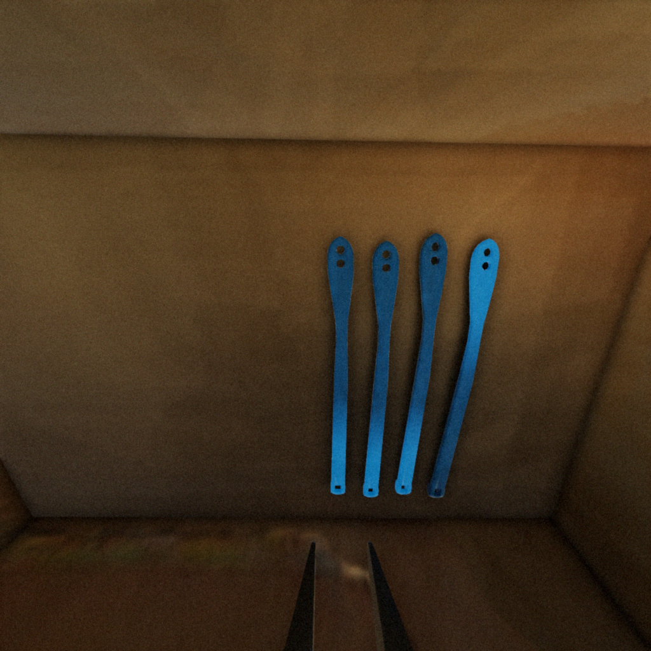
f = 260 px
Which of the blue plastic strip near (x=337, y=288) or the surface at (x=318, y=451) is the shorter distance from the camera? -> blue plastic strip near (x=337, y=288)
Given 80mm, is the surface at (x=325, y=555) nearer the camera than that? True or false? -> false
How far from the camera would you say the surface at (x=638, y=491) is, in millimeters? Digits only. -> 111
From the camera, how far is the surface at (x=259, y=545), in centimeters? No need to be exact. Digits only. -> 15
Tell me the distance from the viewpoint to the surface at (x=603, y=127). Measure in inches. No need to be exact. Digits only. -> 3
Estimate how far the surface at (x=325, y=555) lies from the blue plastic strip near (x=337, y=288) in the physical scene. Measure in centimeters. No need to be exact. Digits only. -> 15
